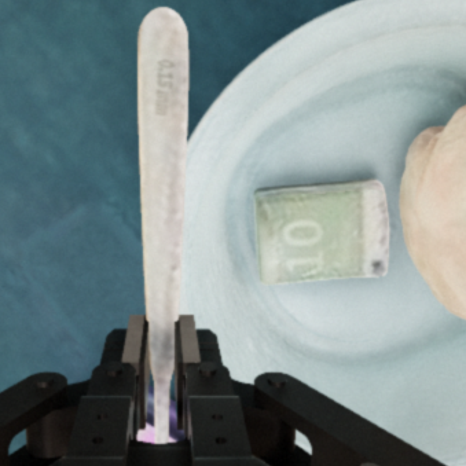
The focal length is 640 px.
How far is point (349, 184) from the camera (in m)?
0.368
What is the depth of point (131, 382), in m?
0.170
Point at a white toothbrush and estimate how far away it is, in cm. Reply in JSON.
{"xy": [157, 231], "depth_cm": 20.0}
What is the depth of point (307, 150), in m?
0.377
